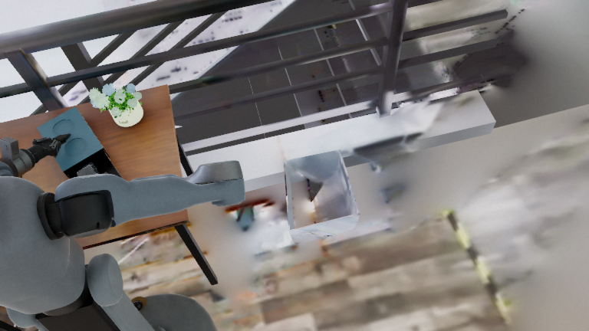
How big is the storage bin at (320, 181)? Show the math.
True span ≈ 38.8 cm
Opposite edges: (308, 156), (327, 236)
Span in pixels = √((327 − 308)² + (236 − 156)²) = 82 px
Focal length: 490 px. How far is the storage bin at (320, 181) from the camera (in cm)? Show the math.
Distance = focal length × true span ÷ span in pixels = 490 × 38.8 ÷ 82 = 231.9 cm
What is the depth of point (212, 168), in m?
1.224
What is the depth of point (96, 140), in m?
1.677
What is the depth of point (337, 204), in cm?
238.8
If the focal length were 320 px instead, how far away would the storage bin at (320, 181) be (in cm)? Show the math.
Distance = focal length × true span ÷ span in pixels = 320 × 38.8 ÷ 82 = 151.4 cm
